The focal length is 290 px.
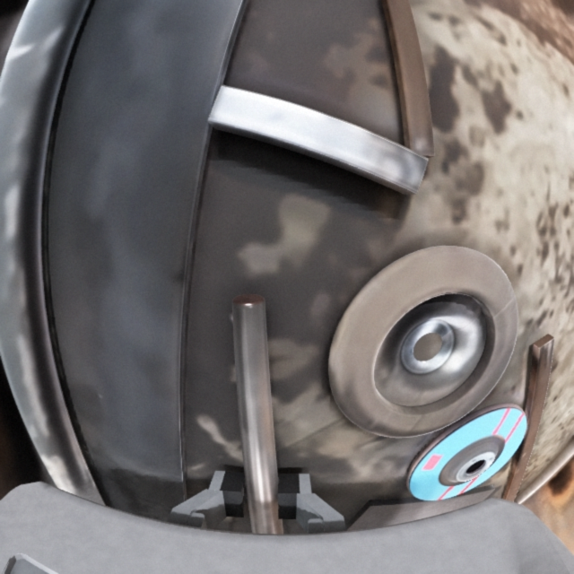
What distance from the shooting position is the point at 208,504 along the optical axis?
0.310 ft

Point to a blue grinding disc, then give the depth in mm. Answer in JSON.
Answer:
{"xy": [493, 438], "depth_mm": 123}

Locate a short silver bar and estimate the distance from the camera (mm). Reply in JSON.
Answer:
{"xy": [341, 144], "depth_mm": 77}

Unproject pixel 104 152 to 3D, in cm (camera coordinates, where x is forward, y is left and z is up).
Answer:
(8.1, 6.4, 4.7)

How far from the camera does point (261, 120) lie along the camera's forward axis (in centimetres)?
7.5

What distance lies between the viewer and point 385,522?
0.15 meters

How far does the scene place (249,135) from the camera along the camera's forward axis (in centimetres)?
8.2

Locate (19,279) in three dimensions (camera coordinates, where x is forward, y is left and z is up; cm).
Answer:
(8.2, 10.7, 0.3)

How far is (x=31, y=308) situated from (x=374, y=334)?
0.448 ft

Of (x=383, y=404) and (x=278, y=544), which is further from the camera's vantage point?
(x=383, y=404)

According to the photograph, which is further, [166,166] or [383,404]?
[383,404]

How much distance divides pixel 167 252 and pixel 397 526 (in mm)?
122

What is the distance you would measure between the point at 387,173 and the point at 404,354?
72 mm

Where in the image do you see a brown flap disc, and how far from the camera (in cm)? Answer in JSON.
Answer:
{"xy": [363, 370], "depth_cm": 10.1}

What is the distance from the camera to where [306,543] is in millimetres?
67

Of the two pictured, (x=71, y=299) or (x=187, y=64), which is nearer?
(x=187, y=64)

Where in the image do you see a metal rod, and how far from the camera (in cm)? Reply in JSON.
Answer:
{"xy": [247, 388], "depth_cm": 9.5}

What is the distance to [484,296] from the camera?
93mm

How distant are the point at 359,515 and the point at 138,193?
0.21m

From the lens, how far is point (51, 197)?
0.09 meters

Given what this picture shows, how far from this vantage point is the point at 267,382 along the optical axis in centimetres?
9.8
